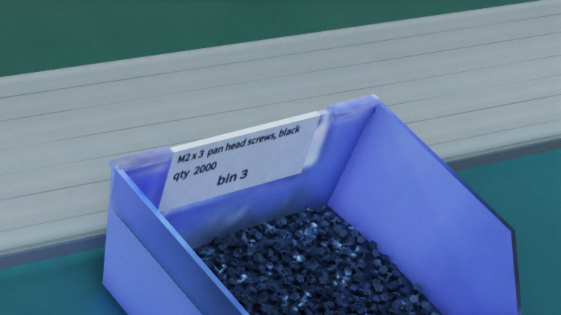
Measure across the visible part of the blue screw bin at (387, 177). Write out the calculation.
True span ≈ 12.6 cm
Edge pixels: (123, 309), (499, 215)
Span in the image = √((499 − 123)² + (309 − 215)²) = 388 px
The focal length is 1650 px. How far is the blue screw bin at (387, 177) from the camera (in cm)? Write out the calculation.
Depth = focal length × true span ÷ span in the image = 1650 × 12.6 ÷ 388 = 53.6 cm
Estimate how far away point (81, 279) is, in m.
0.535
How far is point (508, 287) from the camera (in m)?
0.534
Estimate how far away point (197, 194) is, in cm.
53.4
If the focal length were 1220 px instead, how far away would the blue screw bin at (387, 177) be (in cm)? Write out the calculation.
Depth = focal length × true span ÷ span in the image = 1220 × 12.6 ÷ 388 = 39.6 cm
